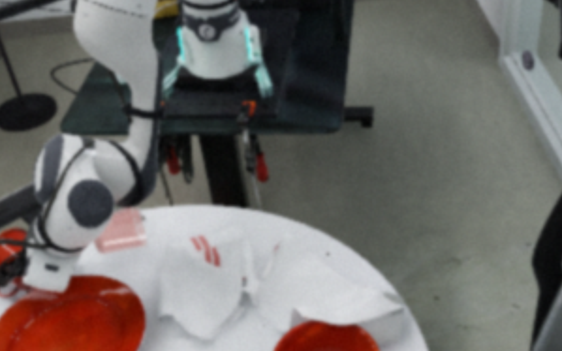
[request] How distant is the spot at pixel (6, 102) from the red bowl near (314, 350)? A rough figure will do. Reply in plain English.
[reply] Around 8 ft, point to point.
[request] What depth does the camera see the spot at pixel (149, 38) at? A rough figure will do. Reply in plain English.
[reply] Approximately 4 ft.
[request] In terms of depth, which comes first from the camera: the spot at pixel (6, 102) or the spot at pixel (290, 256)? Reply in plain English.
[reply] The spot at pixel (290, 256) is closest.
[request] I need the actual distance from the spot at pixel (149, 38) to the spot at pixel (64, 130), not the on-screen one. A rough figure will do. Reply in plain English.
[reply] Approximately 2 ft.
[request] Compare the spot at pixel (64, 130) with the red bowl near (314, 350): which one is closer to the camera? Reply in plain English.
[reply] The red bowl near (314, 350) is nearer.
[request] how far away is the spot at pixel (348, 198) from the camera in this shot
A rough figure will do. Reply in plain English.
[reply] Estimated at 9 ft.
